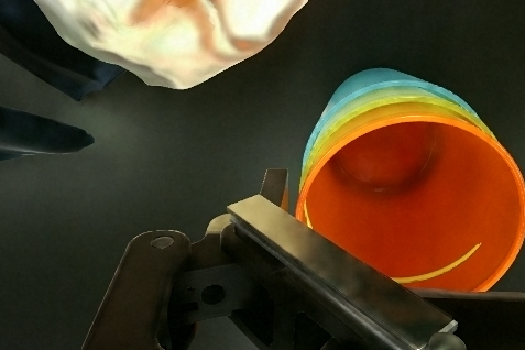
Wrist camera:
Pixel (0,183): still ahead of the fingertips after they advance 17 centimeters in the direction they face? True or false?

false

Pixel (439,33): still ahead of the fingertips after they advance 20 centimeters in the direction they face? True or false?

false

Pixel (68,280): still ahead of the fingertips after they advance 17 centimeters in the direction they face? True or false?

false

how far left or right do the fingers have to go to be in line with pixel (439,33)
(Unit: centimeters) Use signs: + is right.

3.1

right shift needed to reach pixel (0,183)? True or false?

false

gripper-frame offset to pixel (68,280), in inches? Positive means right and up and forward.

(-8.0, -4.8, 4.0)

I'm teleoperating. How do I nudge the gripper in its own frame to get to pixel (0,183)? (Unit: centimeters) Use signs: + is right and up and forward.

(-22.9, -4.9, 10.3)

